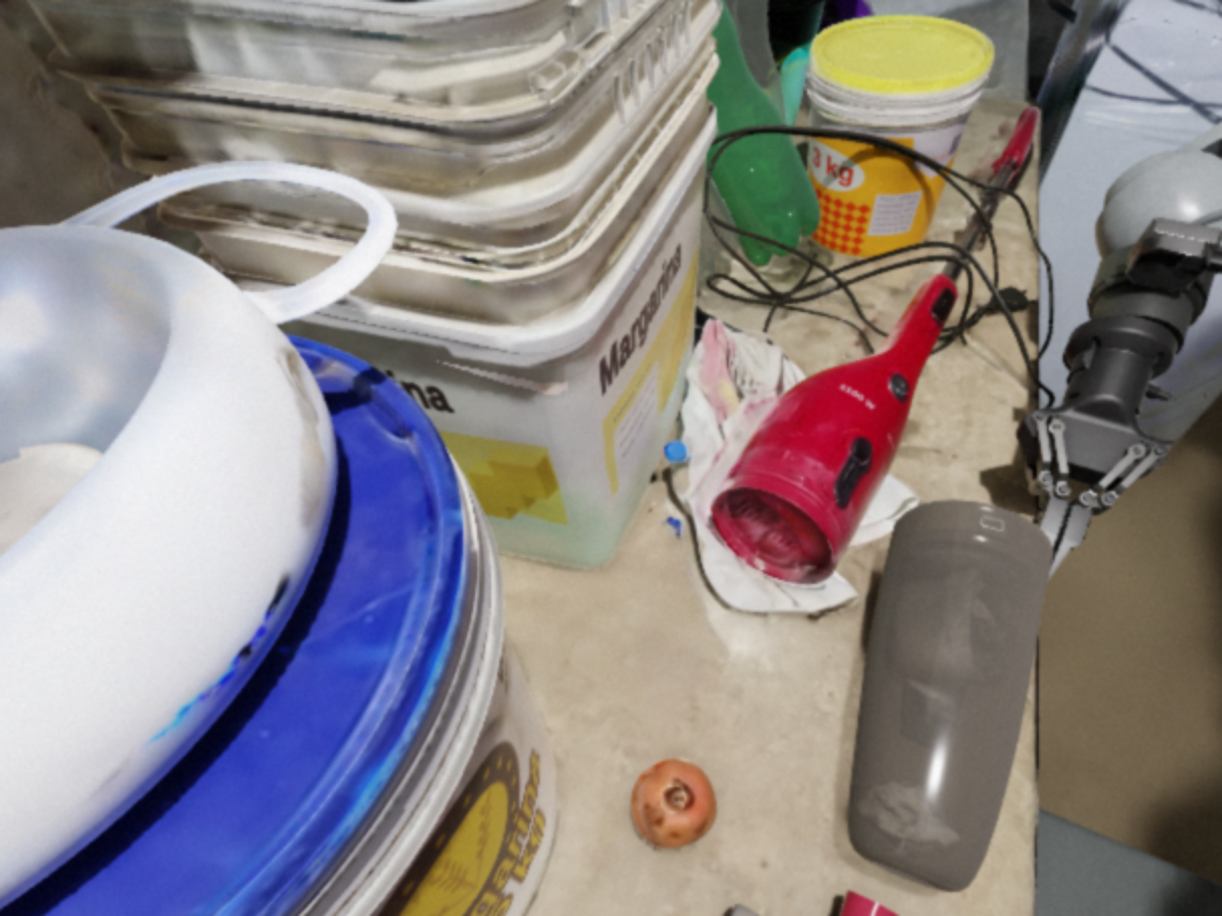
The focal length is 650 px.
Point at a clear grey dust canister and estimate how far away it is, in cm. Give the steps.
Location: (979, 673)
Opposite edges: (909, 879), (978, 502)
Size in the image = √((978 - 909)² + (879 - 502)²) = 383 px
Actual size ≈ 22.7 cm
Depth = focal length × actual size / size in the image = 650 × 22.7 / 383 = 38.5 cm
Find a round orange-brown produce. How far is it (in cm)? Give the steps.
Location: (679, 820)
Opposite edges: (634, 816), (714, 789)
Size in the image = √((714 - 634)² + (816 - 789)²) = 84 px
Actual size ≈ 5.1 cm
Depth = focal length × actual size / size in the image = 650 × 5.1 / 84 = 39.5 cm
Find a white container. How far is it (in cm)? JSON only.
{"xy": [218, 431], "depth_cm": 15.8}
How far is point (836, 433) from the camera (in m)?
0.468
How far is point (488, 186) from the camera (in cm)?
26.0
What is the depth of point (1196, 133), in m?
1.201
